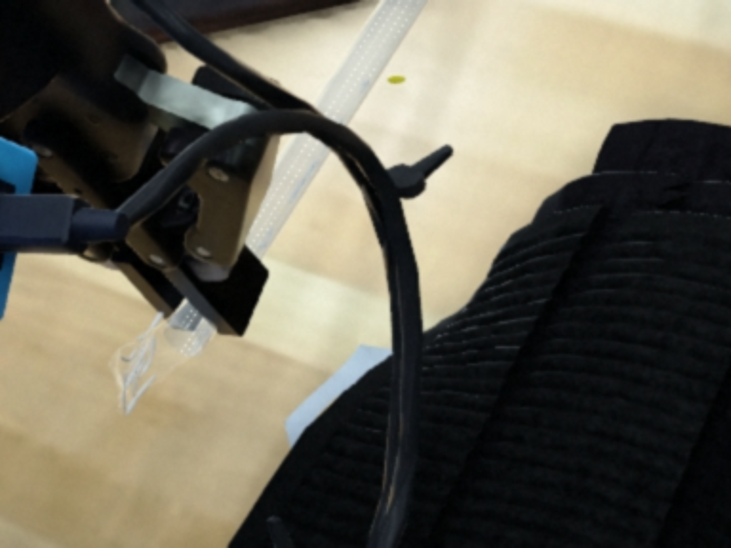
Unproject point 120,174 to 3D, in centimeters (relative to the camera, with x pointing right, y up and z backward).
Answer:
(-6.0, 2.5, -68.9)

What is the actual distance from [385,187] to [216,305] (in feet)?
0.410

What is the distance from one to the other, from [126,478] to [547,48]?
178 mm

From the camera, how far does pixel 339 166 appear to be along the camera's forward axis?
0.841m

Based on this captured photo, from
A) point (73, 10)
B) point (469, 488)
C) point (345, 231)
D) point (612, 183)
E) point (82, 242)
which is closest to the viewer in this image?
point (82, 242)

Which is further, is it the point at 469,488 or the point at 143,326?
the point at 143,326

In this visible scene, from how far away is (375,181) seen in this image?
0.631 metres

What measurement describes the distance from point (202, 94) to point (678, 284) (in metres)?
0.141

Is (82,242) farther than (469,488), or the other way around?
(469,488)

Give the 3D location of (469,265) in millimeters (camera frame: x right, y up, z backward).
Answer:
(30, 2, -798)

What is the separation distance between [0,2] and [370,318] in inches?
8.22

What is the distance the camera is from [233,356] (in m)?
0.819

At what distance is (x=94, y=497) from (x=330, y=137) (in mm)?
233

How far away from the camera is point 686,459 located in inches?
27.13

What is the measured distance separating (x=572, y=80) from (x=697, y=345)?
0.136m

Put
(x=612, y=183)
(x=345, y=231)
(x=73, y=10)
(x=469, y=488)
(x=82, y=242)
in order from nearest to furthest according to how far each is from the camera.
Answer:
(x=82, y=242) < (x=73, y=10) < (x=469, y=488) < (x=612, y=183) < (x=345, y=231)

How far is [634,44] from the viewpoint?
815mm

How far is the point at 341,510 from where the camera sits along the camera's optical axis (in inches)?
28.29

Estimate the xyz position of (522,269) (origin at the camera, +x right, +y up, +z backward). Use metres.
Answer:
(0.043, 0.001, -0.764)

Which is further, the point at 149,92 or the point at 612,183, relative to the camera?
the point at 612,183

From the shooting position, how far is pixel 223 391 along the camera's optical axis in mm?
813

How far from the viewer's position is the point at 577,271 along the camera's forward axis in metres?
0.751

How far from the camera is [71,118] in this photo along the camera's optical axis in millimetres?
669
